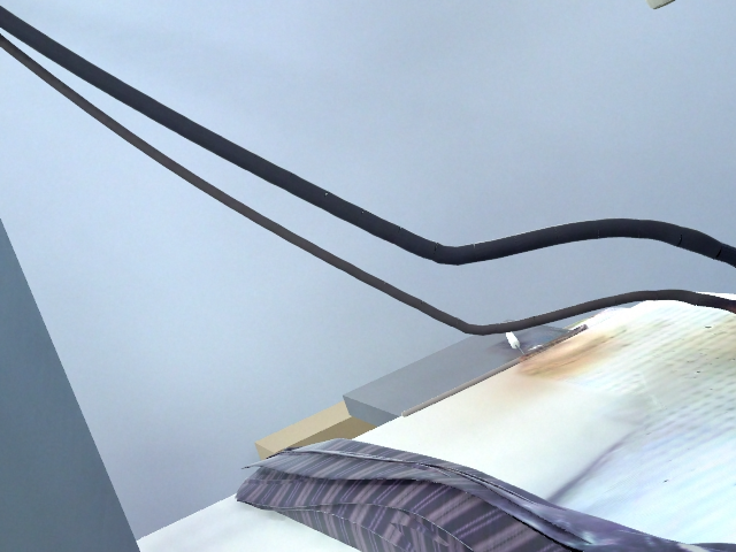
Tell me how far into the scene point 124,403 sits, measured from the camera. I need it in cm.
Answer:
Approximately 238cm.
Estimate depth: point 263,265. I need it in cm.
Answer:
Approximately 245cm.
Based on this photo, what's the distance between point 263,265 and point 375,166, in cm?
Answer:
Approximately 30cm.
